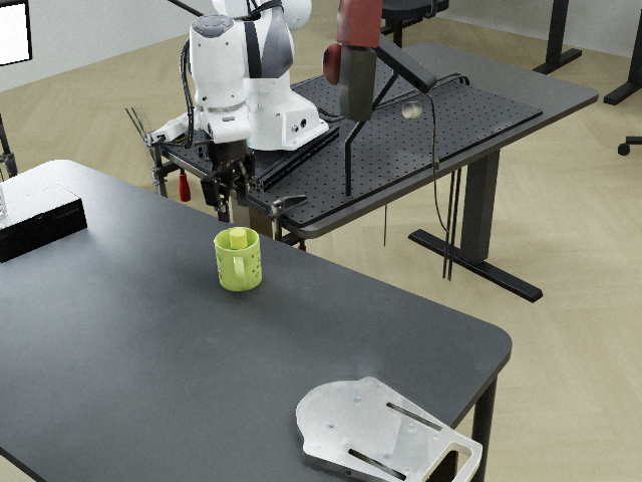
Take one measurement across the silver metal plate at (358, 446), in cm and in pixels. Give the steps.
Real span ≈ 28.6 cm
Edge pixels: (297, 405), (478, 465)
Span in pixels = sqrt((478 - 297)^2 + (465 - 405)^2) = 191 px
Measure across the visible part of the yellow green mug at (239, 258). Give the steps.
Real span ≈ 8.4 cm
Edge pixels: (216, 260), (260, 257)
Span in pixels = sqrt((260 - 216)^2 + (260 - 257)^2) = 44 px
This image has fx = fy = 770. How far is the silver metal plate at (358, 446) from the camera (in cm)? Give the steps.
Depth = focal length * real span / span in pixels = 770 * 28.6 / 191 = 115.3 cm
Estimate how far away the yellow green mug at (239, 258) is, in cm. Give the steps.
Depth = focal length * real span / span in pixels = 770 * 8.4 / 44 = 147.0 cm
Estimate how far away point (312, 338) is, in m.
1.359
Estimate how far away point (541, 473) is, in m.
2.014
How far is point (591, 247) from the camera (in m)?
2.914
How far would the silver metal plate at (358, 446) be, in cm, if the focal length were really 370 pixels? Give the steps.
Depth = focal length * real span / span in pixels = 370 * 28.6 / 191 = 55.4 cm
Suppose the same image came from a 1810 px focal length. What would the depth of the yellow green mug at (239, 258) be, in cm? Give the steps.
Depth = focal length * real span / span in pixels = 1810 * 8.4 / 44 = 345.5 cm
